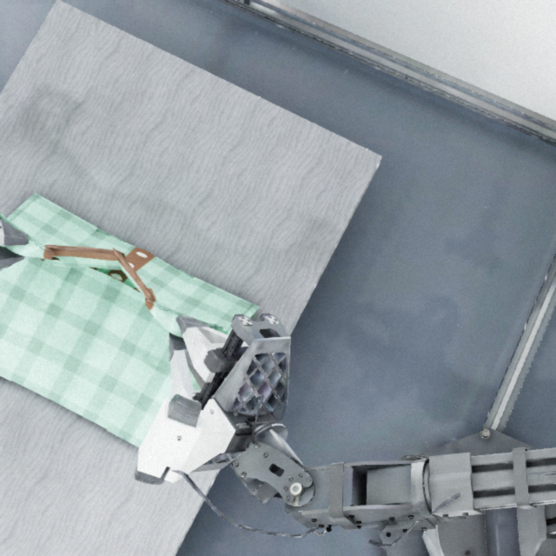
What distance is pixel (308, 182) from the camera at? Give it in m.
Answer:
Roughly 1.67 m.
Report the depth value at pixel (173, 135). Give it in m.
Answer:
Roughly 1.68 m.
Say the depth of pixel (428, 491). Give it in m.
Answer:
Roughly 1.29 m.
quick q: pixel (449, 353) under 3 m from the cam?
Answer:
Yes.
